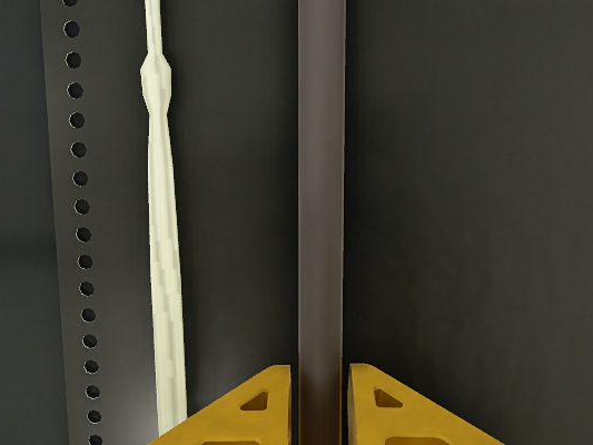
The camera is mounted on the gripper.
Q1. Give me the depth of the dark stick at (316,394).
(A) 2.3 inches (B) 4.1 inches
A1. (B) 4.1 inches

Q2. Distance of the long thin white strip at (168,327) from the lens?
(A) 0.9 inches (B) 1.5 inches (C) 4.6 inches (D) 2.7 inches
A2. (C) 4.6 inches

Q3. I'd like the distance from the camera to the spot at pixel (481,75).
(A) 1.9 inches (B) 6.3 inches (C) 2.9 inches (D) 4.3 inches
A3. (D) 4.3 inches

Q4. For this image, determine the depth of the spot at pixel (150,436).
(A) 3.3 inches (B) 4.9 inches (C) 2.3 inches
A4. (B) 4.9 inches

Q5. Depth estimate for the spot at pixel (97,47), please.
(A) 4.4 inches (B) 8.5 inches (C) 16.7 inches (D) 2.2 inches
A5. (A) 4.4 inches

